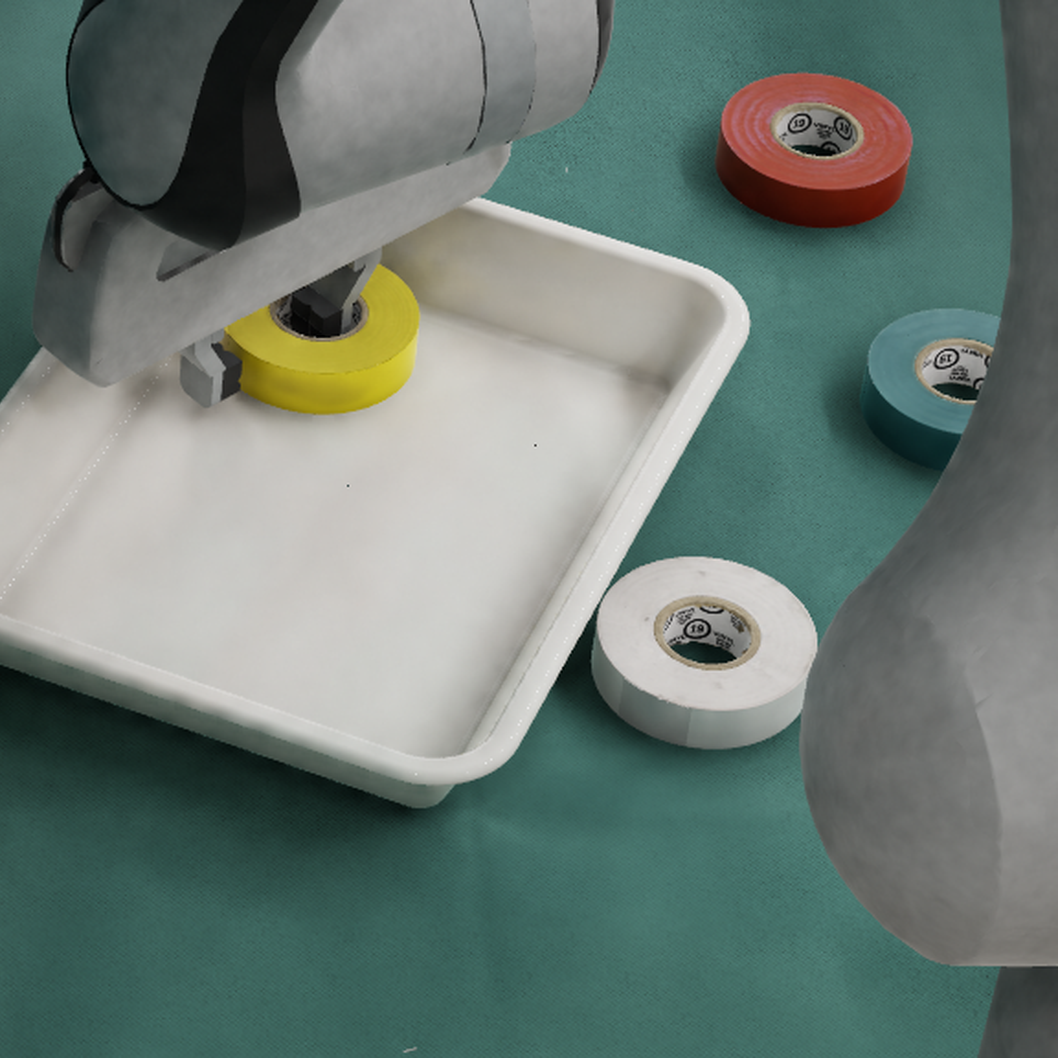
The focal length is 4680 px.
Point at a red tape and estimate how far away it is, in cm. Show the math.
Position in the image: (845, 197)
Edges: (718, 134), (907, 166)
Size in pixels = √((907 - 718)² + (166 - 134)²) = 192 px
Real size ≈ 7.4 cm
Depth = focal length · real size / size in pixels = 4680 · 7.4 / 192 = 180.4 cm
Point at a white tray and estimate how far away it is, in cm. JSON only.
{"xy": [146, 548], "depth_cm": 166.1}
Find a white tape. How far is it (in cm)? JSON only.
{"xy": [759, 643], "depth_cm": 161.3}
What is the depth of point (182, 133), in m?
1.449
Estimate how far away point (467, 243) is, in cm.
175.1
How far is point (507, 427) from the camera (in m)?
1.717
